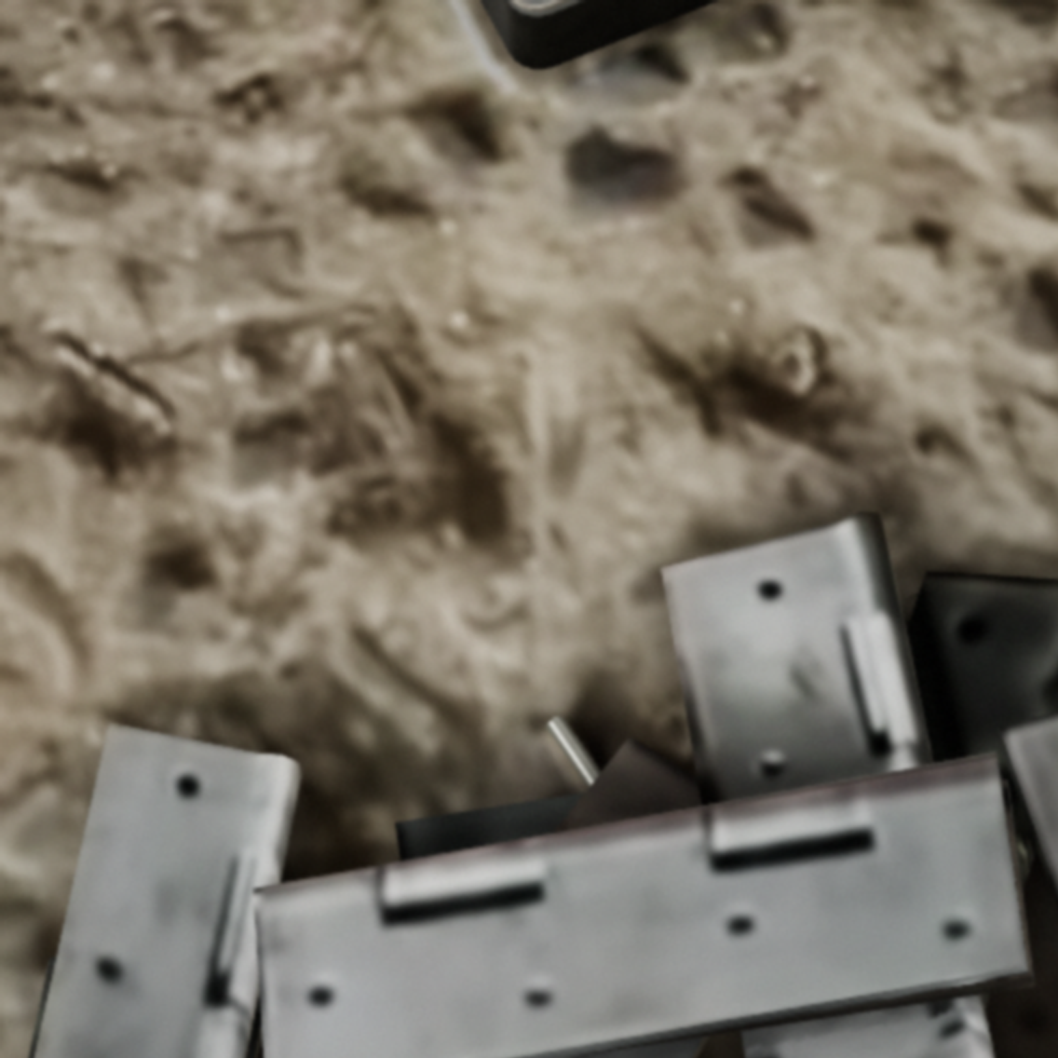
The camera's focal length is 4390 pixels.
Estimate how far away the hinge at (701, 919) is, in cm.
70.1
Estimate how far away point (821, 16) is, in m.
0.809
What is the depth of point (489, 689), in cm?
75.3
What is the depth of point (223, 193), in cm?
79.0
